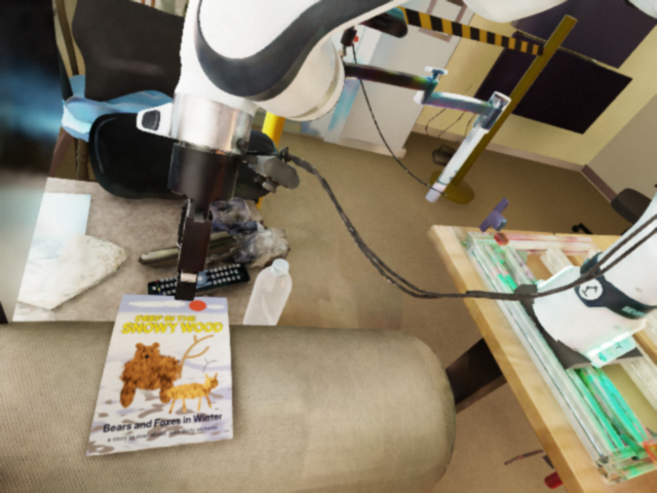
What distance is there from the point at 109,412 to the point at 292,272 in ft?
4.219

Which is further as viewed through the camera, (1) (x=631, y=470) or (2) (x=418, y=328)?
(2) (x=418, y=328)

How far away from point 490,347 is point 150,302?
61.7cm

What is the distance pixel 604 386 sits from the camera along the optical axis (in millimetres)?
648

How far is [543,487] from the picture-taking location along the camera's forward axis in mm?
1397

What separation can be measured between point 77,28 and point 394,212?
173.6cm

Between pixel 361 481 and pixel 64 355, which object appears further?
pixel 361 481

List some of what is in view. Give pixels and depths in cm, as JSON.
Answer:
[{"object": "remote control", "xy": [224, 275], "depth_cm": 75.9}, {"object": "crumpled whitish wrapping", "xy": [39, 285], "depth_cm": 63.3}, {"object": "book", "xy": [180, 342], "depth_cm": 50.8}, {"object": "translucent bottle", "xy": [271, 291], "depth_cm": 61.1}]

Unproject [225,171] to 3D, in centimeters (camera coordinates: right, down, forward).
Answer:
(-11.6, -8.5, 41.1)

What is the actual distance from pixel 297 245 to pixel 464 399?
117.5 centimetres

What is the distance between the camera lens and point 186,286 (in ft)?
1.393

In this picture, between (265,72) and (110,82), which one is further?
(110,82)

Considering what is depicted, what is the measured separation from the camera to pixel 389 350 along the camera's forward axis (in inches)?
24.51

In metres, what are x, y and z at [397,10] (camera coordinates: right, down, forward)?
(0.120, -0.407, 0.634)

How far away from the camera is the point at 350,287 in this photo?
176.2 cm

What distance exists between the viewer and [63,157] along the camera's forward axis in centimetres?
169.3

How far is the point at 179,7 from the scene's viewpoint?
6.168ft

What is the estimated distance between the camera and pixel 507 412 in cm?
157.2
